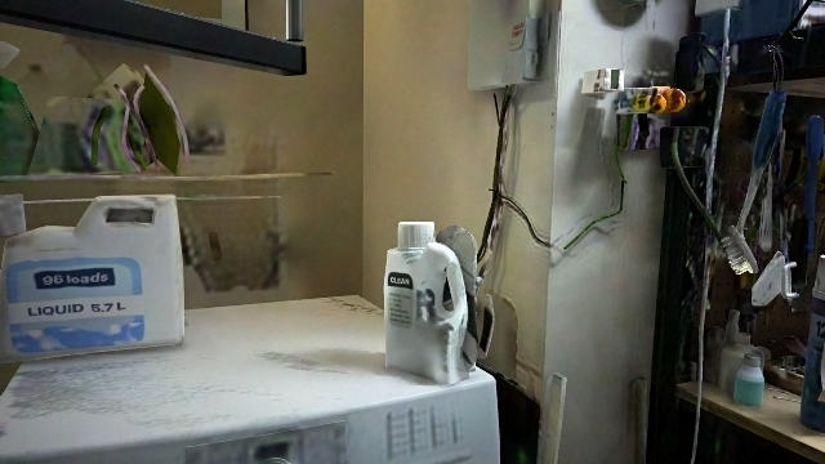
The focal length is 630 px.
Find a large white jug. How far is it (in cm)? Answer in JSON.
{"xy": [117, 267], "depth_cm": 104.8}
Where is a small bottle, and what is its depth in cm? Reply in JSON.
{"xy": [750, 386], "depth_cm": 99.0}
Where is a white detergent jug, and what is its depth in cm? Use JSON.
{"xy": [450, 348], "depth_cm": 90.0}
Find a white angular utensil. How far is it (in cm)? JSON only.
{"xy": [763, 295], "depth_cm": 91.1}
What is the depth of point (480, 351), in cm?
91.2
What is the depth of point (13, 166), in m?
1.260
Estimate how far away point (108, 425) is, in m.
0.770
